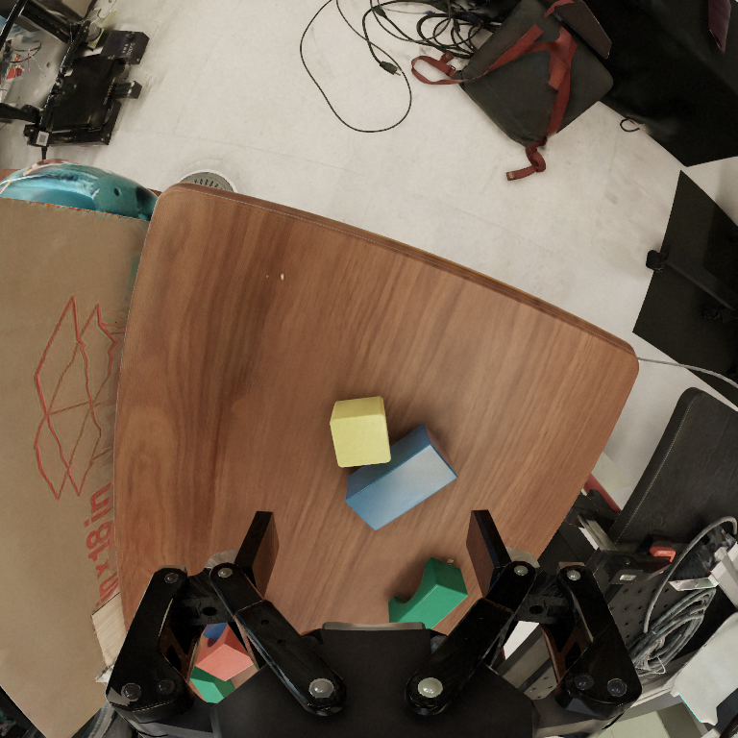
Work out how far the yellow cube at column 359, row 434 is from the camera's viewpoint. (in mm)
196 millimetres
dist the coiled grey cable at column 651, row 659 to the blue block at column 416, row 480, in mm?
471 millimetres
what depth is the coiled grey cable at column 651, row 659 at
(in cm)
28.9 centimetres
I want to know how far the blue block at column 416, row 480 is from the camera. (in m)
0.203 metres
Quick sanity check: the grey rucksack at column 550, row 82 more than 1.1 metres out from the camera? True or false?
false
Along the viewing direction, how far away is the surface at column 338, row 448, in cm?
19.8 centimetres
